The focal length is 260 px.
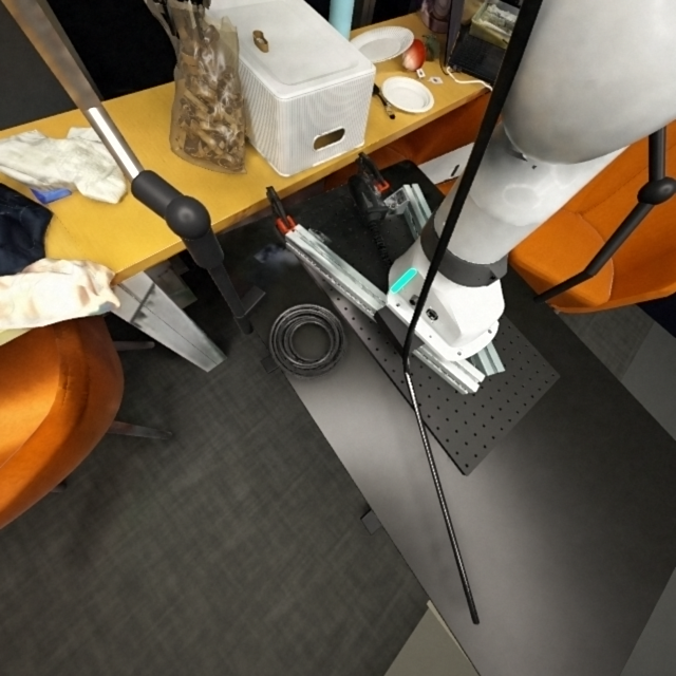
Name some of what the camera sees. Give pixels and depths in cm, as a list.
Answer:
- cream cloth (33, 292): 43.1 cm
- radish (414, 60): 84.4 cm
- white plate (381, 40): 87.6 cm
- black laptop (464, 57): 94.6 cm

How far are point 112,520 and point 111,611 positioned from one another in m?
0.274

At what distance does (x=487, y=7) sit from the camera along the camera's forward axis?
1089 millimetres

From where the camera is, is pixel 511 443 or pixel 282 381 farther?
pixel 282 381

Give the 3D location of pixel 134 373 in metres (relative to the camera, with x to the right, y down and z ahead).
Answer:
(-0.891, 0.155, 1.126)

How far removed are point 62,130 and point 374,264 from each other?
0.780 meters

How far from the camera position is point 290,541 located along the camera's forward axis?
101.5 centimetres

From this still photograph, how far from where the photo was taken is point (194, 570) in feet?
3.090

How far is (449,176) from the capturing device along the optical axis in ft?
3.052

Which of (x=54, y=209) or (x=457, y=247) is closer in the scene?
(x=457, y=247)

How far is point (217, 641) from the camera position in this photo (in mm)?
890

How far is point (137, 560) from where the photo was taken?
927 millimetres

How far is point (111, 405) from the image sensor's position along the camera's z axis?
62.2 centimetres

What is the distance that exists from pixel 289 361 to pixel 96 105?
0.363 m

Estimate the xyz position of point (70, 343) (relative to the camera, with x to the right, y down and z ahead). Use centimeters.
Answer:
(-55.6, 1.2, 53.3)

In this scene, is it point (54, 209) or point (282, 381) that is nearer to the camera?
point (54, 209)

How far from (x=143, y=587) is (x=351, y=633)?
2.519 ft

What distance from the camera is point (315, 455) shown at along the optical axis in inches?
44.42
